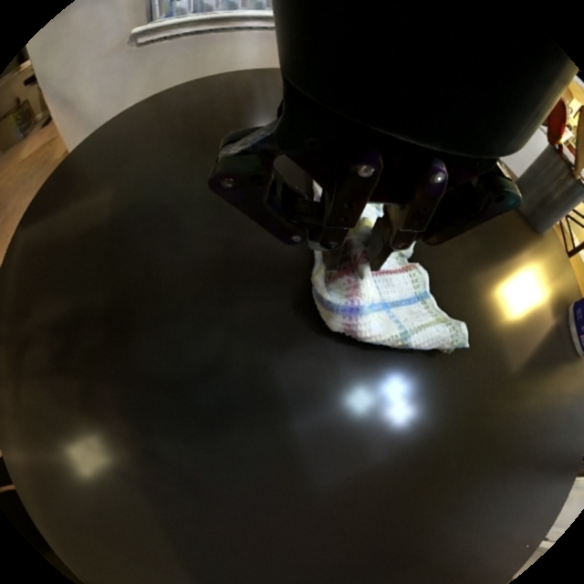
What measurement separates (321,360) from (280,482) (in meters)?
0.094

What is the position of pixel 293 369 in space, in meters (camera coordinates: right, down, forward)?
(0.001, 0.055, 0.172)

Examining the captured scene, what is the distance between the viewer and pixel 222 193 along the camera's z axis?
88mm

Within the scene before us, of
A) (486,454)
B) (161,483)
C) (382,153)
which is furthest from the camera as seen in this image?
(486,454)

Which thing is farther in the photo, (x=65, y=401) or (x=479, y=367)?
(x=479, y=367)

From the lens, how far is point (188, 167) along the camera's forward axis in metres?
0.240

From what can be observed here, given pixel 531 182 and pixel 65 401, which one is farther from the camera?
pixel 531 182

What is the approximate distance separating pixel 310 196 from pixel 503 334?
0.267 metres

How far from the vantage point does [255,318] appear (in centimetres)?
18.3

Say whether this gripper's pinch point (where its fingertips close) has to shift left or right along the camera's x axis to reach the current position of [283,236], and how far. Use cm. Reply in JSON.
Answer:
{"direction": "left", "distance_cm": 4.6}

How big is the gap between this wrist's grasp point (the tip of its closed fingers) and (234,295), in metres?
0.092

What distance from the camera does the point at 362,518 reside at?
129mm

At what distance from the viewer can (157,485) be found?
12.1 cm

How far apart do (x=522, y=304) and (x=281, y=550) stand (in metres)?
0.382

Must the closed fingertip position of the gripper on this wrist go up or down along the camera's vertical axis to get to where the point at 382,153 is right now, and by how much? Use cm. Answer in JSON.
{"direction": "up", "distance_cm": 2.1}

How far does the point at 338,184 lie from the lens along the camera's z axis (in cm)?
7.7

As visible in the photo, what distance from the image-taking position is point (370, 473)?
146mm

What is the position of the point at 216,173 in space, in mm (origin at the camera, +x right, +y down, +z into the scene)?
(-26, -42, 79)

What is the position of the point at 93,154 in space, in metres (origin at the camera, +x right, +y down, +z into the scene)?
(-0.283, -0.196, 0.240)

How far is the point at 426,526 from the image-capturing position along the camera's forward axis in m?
0.125

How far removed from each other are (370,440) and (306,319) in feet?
0.346

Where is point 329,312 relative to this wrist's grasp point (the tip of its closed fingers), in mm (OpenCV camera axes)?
(-17, 38, -1)

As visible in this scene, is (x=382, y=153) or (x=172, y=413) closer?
(x=382, y=153)

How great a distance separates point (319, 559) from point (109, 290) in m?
0.276

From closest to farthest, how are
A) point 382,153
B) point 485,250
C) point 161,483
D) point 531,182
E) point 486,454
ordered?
point 382,153
point 161,483
point 486,454
point 485,250
point 531,182

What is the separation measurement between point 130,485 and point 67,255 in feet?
0.714

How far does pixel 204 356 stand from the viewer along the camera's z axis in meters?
0.167
